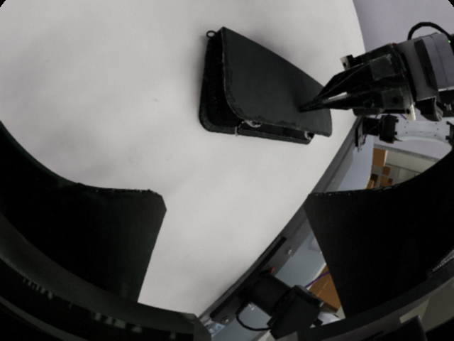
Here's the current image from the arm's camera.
Check whether the end effector's approach axis comes within 5 centimetres of the surface at <98, 133>.
Answer:
nope
Check whether the end effector's approach axis comes within 4.4 centimetres of the surface at <176, 226>.
Answer:
nope
The surface at <256, 226> is to the right of the end effector, true?
Answer:
yep
